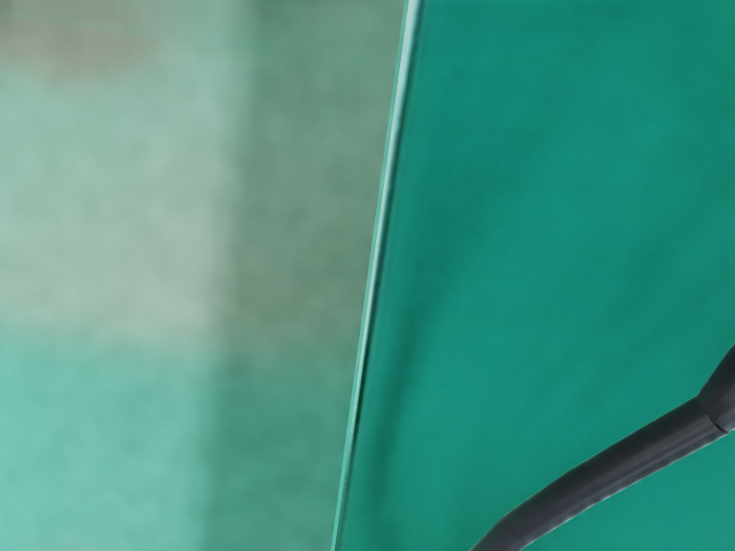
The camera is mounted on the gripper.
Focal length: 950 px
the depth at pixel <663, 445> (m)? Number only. 0.102
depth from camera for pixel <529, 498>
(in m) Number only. 0.115
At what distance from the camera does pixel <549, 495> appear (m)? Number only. 0.112
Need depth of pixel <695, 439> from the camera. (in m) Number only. 0.100
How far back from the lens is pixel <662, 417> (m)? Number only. 0.103
